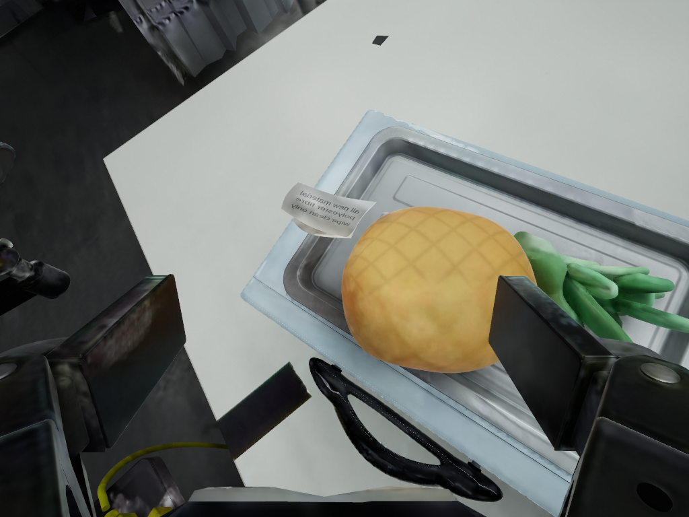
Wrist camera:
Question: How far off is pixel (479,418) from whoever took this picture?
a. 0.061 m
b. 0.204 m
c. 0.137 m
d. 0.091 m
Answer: b

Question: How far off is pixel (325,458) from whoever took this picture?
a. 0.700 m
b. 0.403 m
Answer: b

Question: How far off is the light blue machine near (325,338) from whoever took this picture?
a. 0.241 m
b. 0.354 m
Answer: a

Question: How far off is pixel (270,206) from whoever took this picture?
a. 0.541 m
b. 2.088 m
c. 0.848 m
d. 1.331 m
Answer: a

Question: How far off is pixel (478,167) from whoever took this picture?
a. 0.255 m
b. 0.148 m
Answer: a

